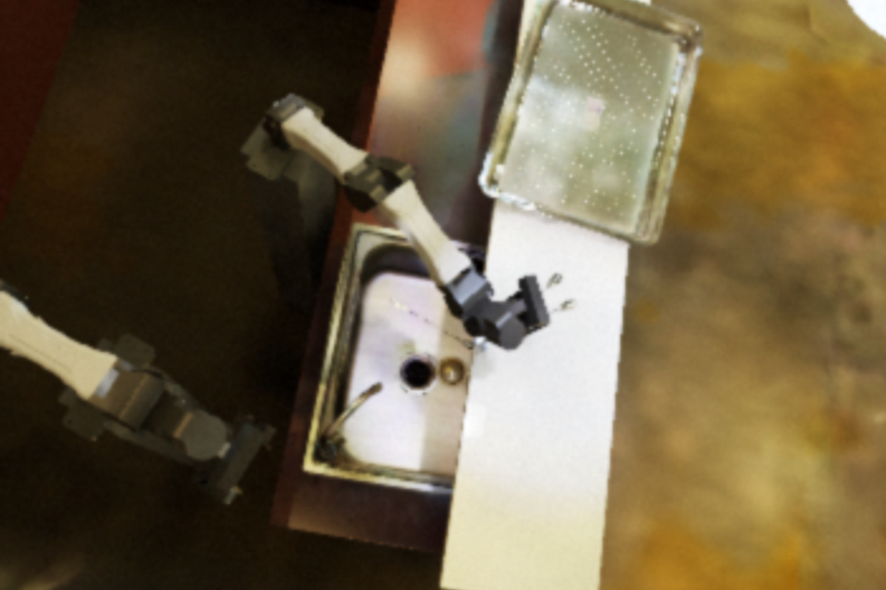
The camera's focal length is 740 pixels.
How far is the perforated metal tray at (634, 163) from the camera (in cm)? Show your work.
Physical span ≈ 39.2 cm
Edge pixels: (511, 81), (681, 136)
Span in pixels = √((681 − 511)² + (136 − 81)²) = 179 px
Depth = focal length × physical span ÷ span in pixels = 740 × 39.2 ÷ 179 = 162.1 cm
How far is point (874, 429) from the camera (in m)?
2.61
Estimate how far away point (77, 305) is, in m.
2.42
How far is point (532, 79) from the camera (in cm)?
166.4
